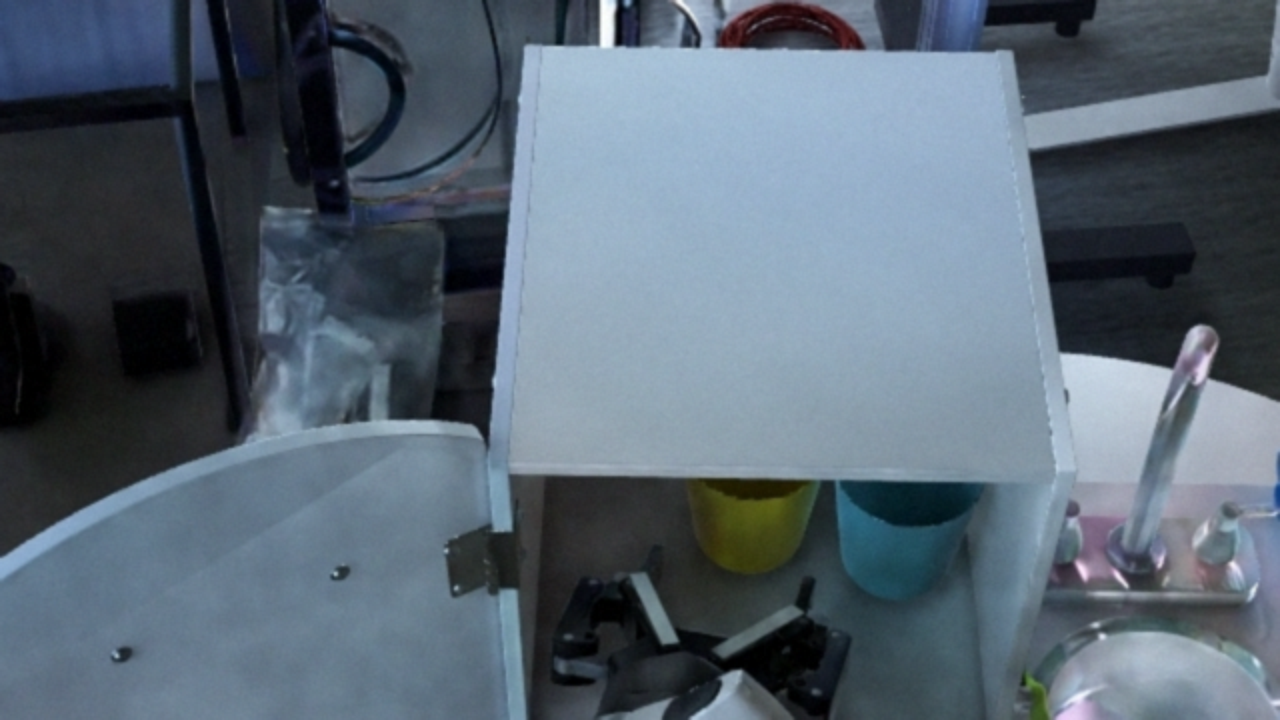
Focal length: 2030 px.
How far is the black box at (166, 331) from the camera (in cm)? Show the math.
True size ≈ 11.5 cm
Opposite edges: (116, 340), (195, 326)
Size in pixels = √((195 − 116)² + (340 − 326)²) = 80 px
Distance = focal length × true size ÷ size in pixels = 2030 × 11.5 ÷ 80 = 291.8 cm
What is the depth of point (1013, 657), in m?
0.989
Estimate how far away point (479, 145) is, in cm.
282.9
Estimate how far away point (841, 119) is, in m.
1.028
